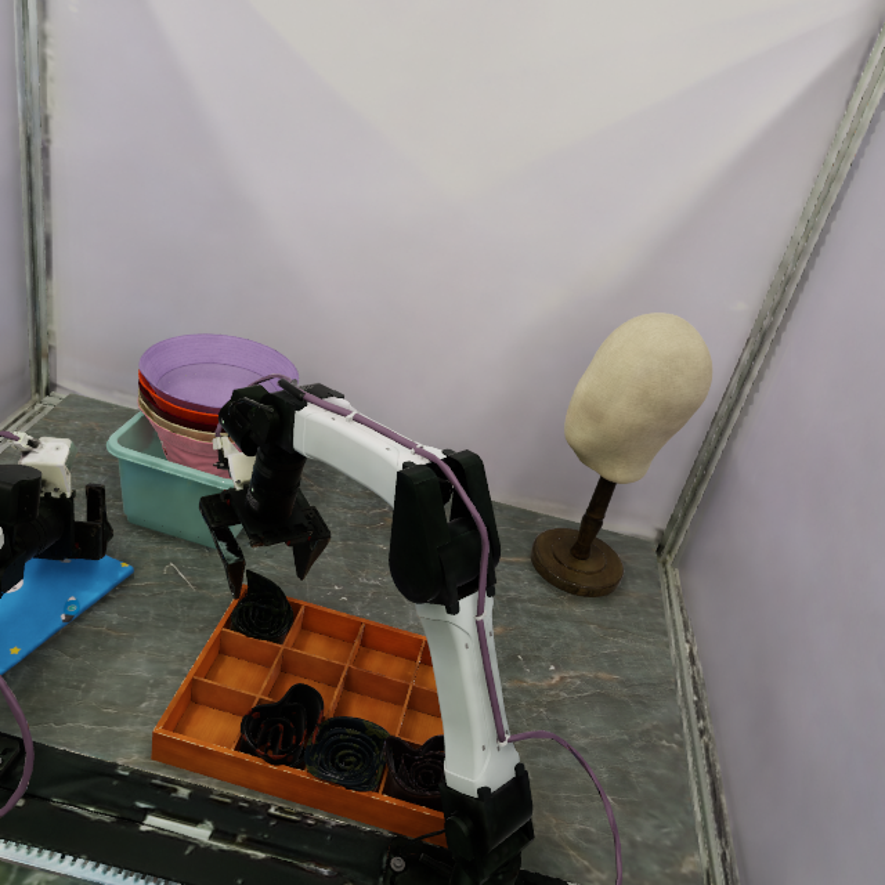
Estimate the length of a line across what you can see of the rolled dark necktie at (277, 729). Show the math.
True size ≈ 9.5 cm
Edges: (267, 763), (293, 684)
Apparent size = √((293 - 267)² + (763 - 684)²) = 83 px
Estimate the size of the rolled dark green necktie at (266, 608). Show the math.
True size ≈ 7.5 cm
Edges: (240, 600), (293, 618)
Apparent size = √((293 - 240)² + (618 - 600)²) = 56 px
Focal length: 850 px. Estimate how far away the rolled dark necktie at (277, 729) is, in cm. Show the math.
Distance from the camera = focal length × true size / apparent size = 850 × 9.5 / 83 = 97.3 cm
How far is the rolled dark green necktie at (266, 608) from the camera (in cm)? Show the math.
Distance from the camera = focal length × true size / apparent size = 850 × 7.5 / 56 = 113.8 cm
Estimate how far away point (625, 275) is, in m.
1.37
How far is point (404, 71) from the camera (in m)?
1.26
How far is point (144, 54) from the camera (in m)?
1.30
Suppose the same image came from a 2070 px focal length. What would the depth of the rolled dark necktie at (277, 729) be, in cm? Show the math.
Distance from the camera = focal length × true size / apparent size = 2070 × 9.5 / 83 = 236.9 cm
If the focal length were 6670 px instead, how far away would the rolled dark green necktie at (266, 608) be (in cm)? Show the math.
Distance from the camera = focal length × true size / apparent size = 6670 × 7.5 / 56 = 893.3 cm
